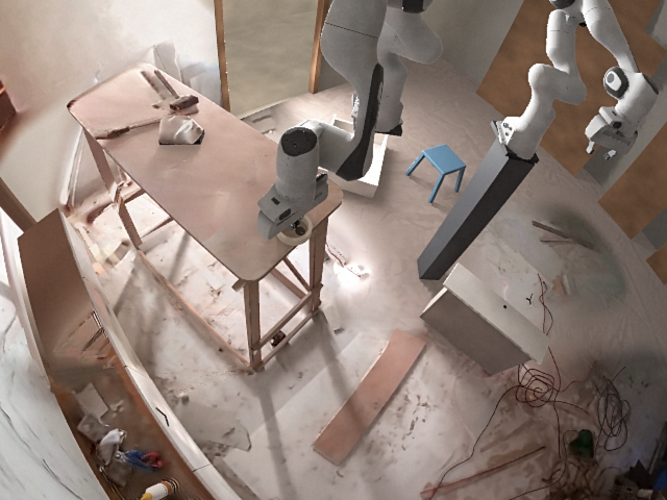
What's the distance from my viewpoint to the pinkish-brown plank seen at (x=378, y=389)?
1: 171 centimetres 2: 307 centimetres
1
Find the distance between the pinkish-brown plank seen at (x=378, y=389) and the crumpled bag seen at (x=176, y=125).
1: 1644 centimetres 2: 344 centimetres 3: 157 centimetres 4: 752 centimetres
3
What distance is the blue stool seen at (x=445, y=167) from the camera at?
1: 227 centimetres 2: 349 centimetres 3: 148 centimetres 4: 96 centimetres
1
